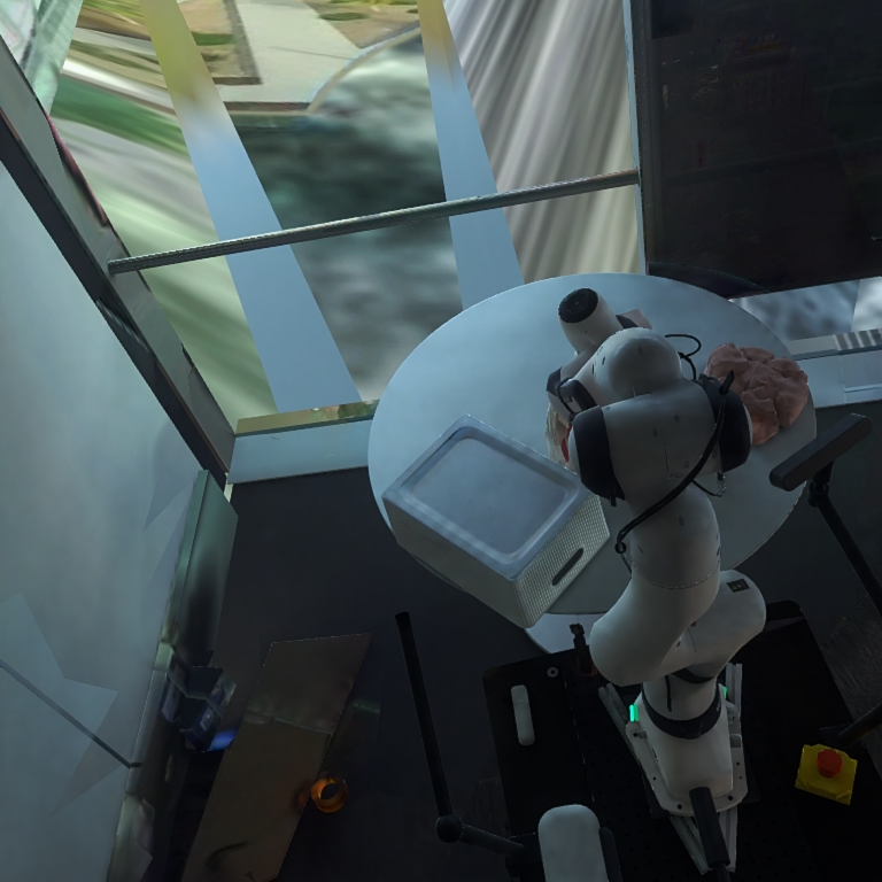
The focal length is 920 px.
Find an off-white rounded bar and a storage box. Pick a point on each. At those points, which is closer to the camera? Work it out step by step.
Off-white rounded bar: at (523, 717), depth ≈ 163.6 cm
Storage box: at (476, 497), depth ≈ 181.0 cm
Compare the depths: 163.6 < 181.0
Answer: off-white rounded bar
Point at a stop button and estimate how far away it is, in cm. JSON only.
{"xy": [817, 766], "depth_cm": 142.6}
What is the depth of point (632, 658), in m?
1.238
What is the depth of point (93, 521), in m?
2.285
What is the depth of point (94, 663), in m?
2.207
